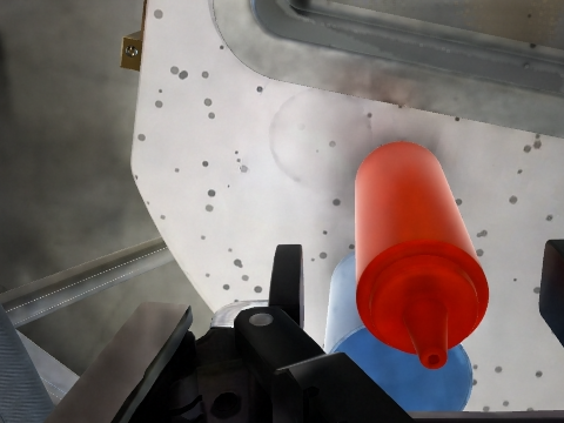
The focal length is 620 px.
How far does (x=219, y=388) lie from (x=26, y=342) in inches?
29.16

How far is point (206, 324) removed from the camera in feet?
3.02

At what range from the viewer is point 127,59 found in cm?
24.0

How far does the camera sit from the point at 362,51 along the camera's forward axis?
0.23 meters

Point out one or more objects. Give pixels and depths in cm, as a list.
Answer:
- red sauce bottle [413, 287]: 15.5 cm

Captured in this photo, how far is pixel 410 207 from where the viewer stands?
17.7cm

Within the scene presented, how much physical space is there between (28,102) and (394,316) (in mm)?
762

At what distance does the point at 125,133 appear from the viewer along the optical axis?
32.31 inches

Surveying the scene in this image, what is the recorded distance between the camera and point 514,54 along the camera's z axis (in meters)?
0.28

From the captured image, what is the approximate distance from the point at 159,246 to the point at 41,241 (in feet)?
0.79

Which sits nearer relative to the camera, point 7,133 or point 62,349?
point 7,133

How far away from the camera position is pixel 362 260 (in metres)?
0.17

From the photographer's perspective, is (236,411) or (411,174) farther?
(411,174)

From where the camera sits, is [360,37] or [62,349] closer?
[360,37]

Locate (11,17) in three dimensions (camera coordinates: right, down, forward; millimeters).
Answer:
(-332, -239, 773)

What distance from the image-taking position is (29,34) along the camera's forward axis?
0.78m

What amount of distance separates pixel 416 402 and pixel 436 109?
106 mm

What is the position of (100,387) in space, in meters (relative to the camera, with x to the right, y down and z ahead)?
(-0.027, 0.026, 0.094)
